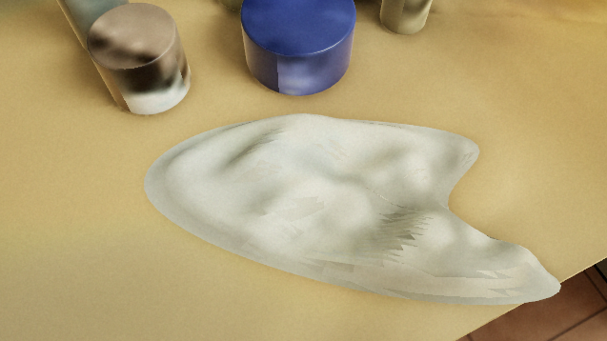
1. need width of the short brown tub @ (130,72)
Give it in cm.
7.0 cm
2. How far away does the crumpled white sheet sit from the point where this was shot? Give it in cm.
35.2 cm
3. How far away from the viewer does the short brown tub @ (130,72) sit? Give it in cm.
38.8 cm
